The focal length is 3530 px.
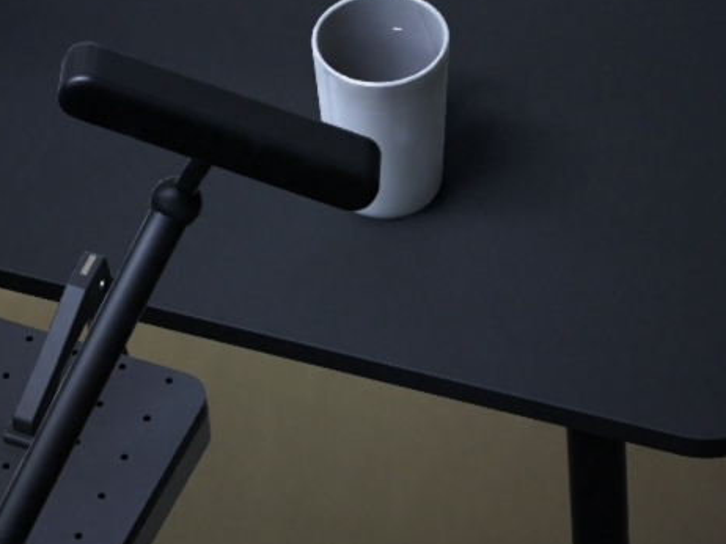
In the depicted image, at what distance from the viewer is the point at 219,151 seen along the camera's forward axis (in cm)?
179.0

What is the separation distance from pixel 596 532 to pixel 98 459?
18.26 inches

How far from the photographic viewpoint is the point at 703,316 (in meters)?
2.172

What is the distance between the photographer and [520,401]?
2.136 meters

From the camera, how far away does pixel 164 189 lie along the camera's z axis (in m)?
1.828

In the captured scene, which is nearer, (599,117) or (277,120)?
(277,120)

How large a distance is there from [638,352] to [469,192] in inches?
6.74

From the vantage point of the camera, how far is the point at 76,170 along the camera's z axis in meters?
2.274

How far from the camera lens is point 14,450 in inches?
80.28

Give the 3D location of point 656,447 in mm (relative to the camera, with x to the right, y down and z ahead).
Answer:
(176, 105, 2123)

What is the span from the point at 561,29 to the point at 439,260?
0.734ft

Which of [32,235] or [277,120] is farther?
[32,235]

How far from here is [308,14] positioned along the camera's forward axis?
236.6 centimetres

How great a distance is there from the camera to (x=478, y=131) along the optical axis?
2287 millimetres

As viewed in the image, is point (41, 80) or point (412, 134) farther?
point (41, 80)

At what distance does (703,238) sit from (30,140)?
1.445 ft

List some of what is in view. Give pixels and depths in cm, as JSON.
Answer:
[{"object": "white mug", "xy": [373, 47], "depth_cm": 222.5}]

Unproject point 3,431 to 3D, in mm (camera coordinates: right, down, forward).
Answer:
(-209, 93, 2049)
